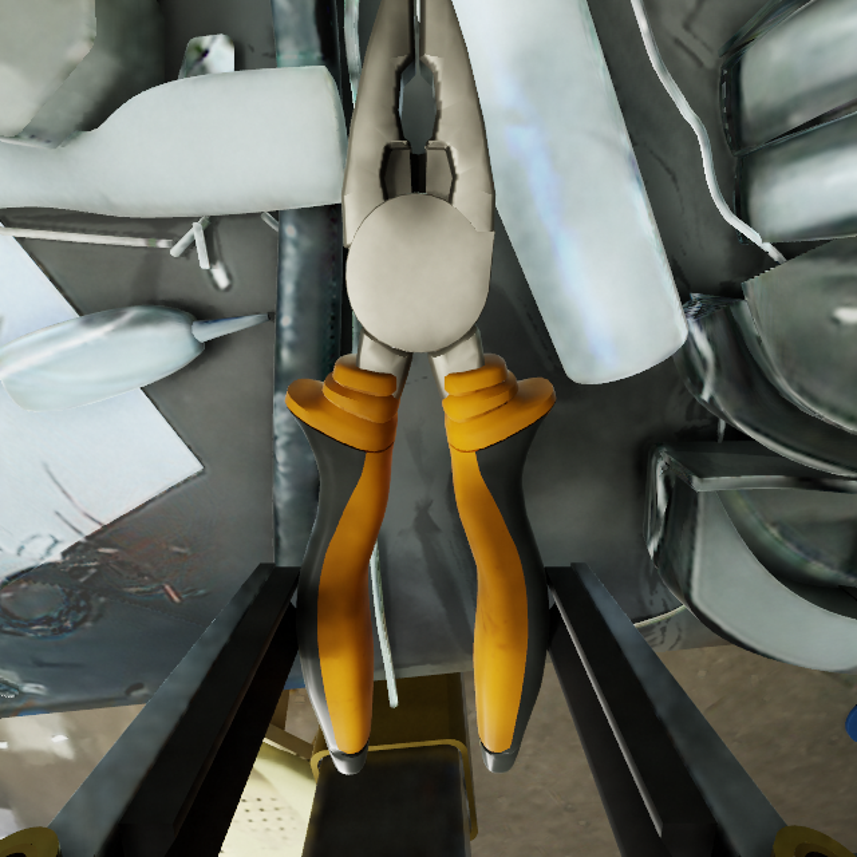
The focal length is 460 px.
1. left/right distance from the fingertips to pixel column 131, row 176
left by 8.1cm
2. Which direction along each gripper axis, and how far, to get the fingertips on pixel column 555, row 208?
right by 3.4cm, then up by 10.5cm, then forward by 0.7cm
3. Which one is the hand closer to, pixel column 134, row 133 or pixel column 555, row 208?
pixel column 555, row 208
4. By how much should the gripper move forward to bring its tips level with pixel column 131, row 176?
about 1.8cm
